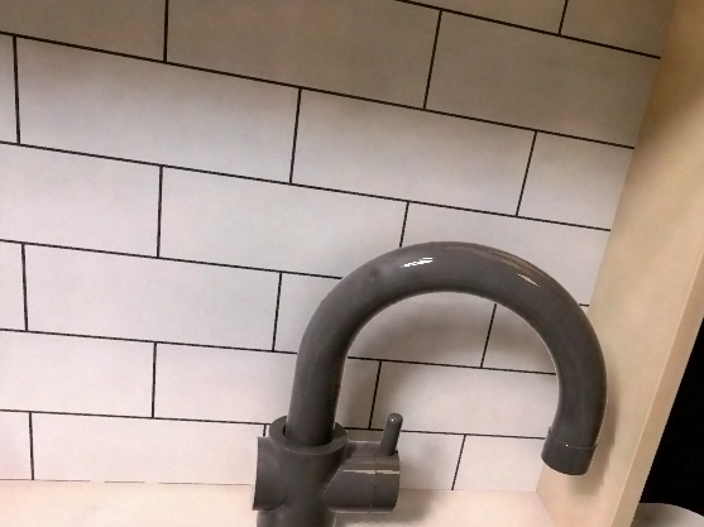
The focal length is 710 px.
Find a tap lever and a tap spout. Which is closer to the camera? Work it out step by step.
Tap lever: pixel (383, 504), depth ≈ 31.1 cm
Tap spout: pixel (333, 327), depth ≈ 27.5 cm
Compare the depths: 27.5 < 31.1
Closer: tap spout
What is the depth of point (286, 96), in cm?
27.4
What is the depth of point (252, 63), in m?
0.27
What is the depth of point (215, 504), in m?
0.33
